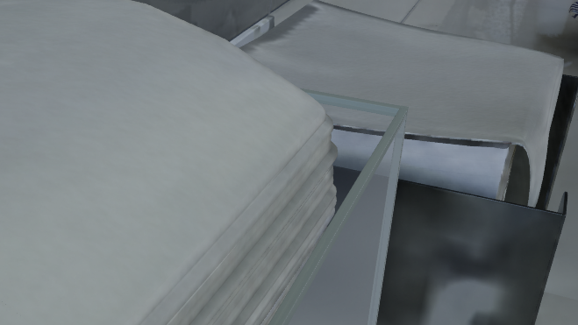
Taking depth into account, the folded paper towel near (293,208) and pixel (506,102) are 17.4 cm apart.
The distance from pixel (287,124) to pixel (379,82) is 16.9 cm.
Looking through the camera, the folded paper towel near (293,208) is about 11.7 cm away.
